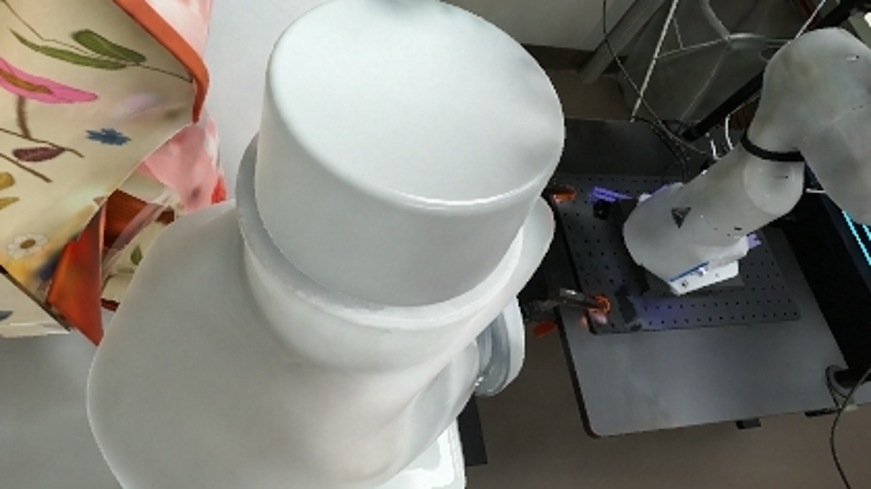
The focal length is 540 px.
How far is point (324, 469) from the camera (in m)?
0.119
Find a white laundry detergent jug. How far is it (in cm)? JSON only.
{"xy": [191, 349], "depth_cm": 12.3}
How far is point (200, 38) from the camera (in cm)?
19.4
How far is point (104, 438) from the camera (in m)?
0.149
